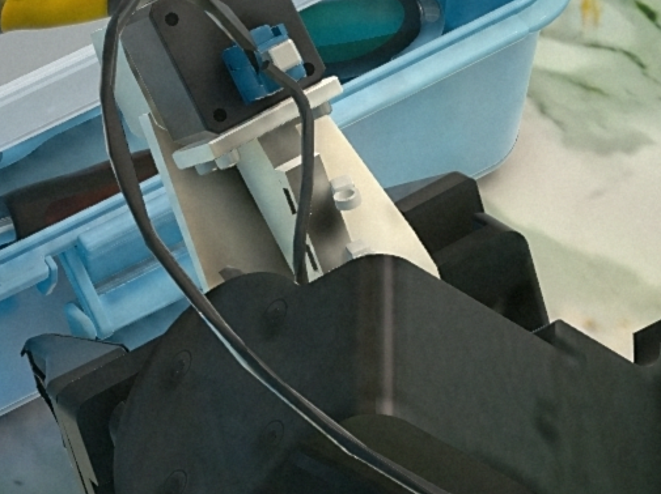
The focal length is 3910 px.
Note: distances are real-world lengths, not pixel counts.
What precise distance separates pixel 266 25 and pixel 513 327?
9.7 centimetres

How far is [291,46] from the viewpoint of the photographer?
798 millimetres

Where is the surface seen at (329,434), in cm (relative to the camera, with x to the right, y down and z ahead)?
(0.0, 3.1, 65.4)

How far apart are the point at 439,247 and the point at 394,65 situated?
6.8 centimetres

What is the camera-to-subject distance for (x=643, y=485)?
758mm

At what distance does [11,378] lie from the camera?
95.2 centimetres

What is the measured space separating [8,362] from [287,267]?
5.00 inches

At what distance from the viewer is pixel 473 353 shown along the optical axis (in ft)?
2.408

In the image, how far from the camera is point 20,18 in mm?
934

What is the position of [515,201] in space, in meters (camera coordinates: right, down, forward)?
(0.048, -0.012, 1.017)

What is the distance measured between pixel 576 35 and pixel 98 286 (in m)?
0.175

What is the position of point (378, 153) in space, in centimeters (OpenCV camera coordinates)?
(1.2, -2.3, 97.2)

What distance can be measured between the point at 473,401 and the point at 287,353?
0.036 m

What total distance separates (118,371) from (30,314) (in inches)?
3.40

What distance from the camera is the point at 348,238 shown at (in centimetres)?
82.7

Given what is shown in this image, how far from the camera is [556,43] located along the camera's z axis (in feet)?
3.435

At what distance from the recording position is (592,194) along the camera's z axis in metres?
1.019

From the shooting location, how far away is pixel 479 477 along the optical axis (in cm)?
72.7
